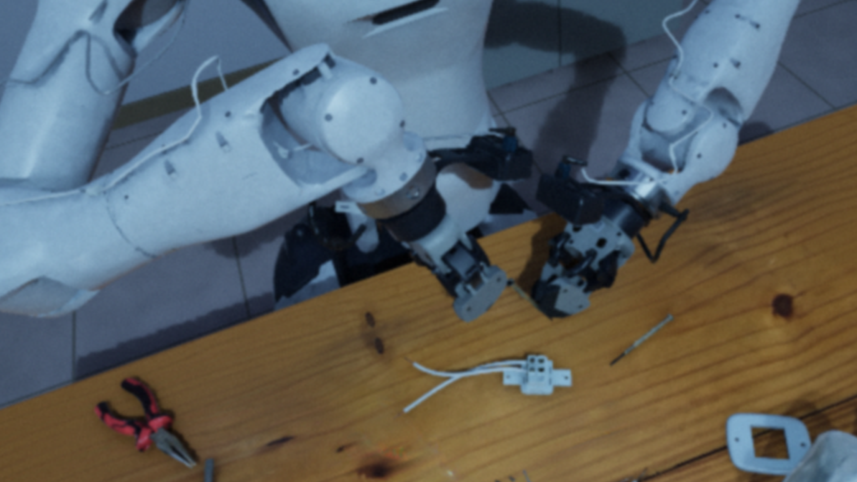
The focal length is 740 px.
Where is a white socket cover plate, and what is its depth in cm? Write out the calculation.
Pixel: (745, 421)
Edge pixels: (765, 473), (769, 414)
Apparent size = √((769 − 765)² + (473 − 414)²) = 59 px
Real size ≈ 6.4 cm
Distance = focal length × real size / apparent size = 740 × 6.4 / 59 = 80.3 cm
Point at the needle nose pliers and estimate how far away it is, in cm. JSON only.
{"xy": [163, 438], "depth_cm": 85.0}
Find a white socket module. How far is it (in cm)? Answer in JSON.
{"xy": [533, 372], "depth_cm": 84.6}
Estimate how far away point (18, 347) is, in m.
1.947
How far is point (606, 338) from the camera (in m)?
0.899
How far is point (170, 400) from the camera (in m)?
0.906
